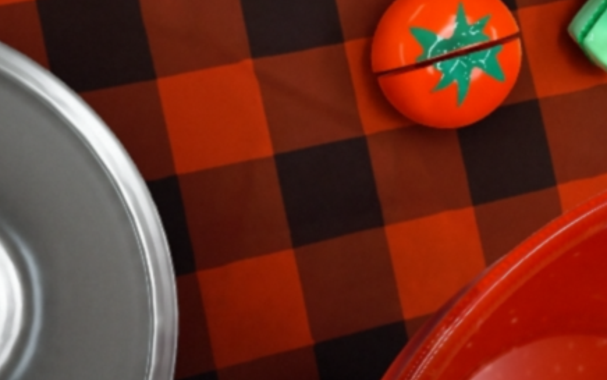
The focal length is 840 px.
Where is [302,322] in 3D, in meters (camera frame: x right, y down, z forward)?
(0.000, 0.055, 0.352)

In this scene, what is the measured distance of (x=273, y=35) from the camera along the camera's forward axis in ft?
1.164

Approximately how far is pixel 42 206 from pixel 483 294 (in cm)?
23.5

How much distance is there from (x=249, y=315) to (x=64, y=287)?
7.4cm

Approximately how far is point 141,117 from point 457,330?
243mm

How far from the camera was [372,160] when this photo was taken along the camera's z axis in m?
0.359

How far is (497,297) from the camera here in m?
0.128

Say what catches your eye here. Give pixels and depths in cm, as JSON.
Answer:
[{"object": "red tomato", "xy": [435, 92], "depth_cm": 32.2}]

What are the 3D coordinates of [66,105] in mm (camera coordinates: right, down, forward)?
(-75, -27, 268)

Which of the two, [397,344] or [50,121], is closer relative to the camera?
[50,121]

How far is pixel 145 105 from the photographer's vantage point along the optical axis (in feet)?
1.135

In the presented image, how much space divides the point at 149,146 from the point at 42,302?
2.90 inches

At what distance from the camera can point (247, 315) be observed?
349 millimetres

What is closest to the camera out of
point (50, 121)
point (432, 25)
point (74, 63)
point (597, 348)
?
point (597, 348)

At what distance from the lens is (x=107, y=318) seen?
31.0cm

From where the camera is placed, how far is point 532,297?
184 millimetres

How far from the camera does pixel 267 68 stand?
35.4 cm

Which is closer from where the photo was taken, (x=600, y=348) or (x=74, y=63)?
(x=600, y=348)
